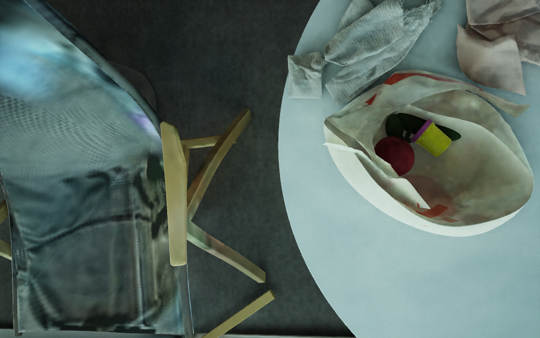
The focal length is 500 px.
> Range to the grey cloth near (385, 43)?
0.87 m
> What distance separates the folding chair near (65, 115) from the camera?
1.37 m
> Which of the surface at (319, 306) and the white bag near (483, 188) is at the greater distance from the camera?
the surface at (319, 306)
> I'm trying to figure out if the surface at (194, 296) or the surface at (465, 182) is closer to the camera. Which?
the surface at (465, 182)
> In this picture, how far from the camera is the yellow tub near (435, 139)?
0.86 m
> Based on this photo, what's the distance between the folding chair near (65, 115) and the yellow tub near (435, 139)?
1.00 m
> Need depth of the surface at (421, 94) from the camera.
0.85 m
